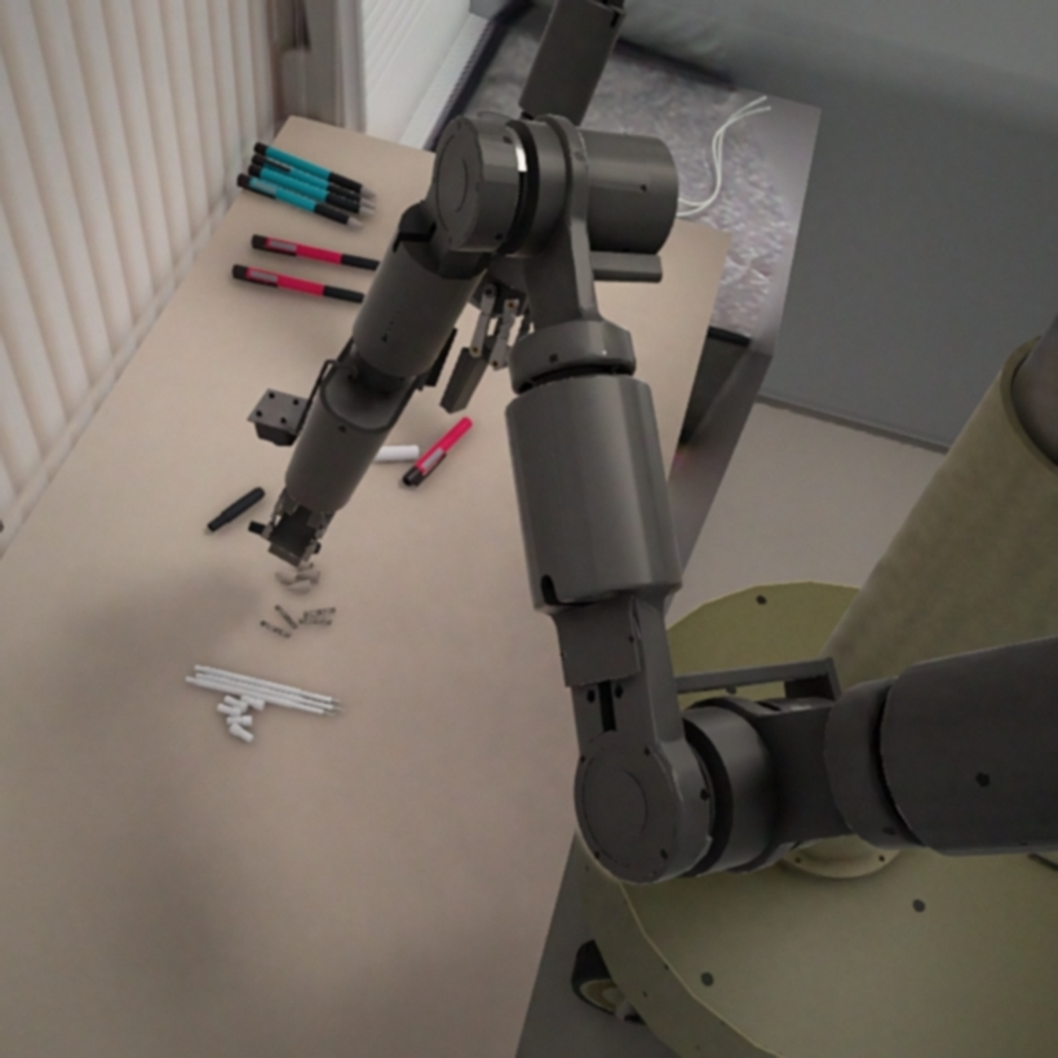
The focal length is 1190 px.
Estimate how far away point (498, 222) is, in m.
0.515
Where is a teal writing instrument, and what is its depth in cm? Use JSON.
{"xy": [314, 181], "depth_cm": 112.9}
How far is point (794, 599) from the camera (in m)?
1.401
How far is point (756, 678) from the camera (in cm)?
54.1
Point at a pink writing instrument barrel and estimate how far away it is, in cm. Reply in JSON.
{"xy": [415, 477], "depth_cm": 93.8}
